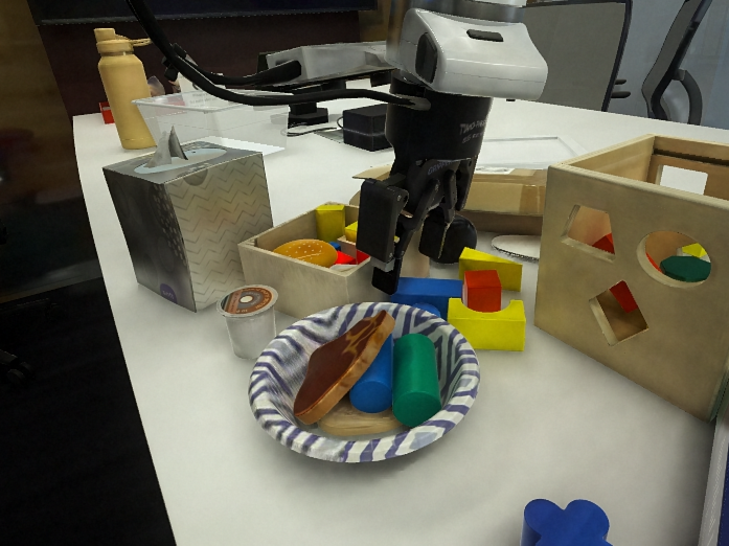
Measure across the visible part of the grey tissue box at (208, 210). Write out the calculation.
Actual size ~ 15.4 cm
Endpoints: (124, 237), (268, 192)
Size in pixels = sqrt((268 - 124)**2 + (237 - 192)**2) = 151 px
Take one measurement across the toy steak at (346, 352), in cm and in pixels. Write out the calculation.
Actual size ~ 9.0 cm
Endpoints: (293, 412), (385, 310)
Size in pixels = sqrt((385 - 293)**2 + (412 - 310)**2) = 137 px
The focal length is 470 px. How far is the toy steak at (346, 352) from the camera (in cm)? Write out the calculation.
Distance = focal length * actual size / size in pixels = 470 * 9.0 / 137 = 30.9 cm
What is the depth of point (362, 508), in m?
0.259
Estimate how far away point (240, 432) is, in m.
0.314
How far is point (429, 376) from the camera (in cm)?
30.1
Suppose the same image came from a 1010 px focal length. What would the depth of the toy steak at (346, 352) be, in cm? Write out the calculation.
Distance = focal length * actual size / size in pixels = 1010 * 9.0 / 137 = 66.4 cm
